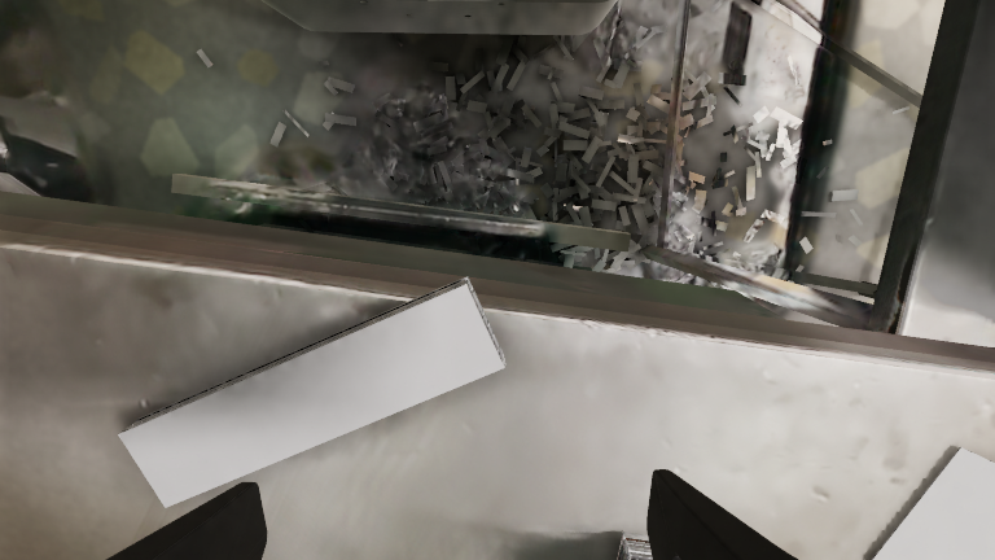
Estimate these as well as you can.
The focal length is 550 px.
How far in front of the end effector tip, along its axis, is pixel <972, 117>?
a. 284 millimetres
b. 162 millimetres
a
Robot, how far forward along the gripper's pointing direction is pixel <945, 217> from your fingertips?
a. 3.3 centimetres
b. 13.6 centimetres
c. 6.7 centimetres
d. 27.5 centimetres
d
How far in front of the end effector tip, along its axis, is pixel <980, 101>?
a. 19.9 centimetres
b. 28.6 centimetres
b
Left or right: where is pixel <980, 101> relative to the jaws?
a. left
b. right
b
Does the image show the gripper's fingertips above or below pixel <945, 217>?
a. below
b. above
a
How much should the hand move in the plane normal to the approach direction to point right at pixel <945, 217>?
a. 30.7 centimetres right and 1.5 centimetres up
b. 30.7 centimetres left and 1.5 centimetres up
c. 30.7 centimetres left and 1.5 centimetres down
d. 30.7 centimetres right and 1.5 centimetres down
d
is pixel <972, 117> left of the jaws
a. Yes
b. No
b
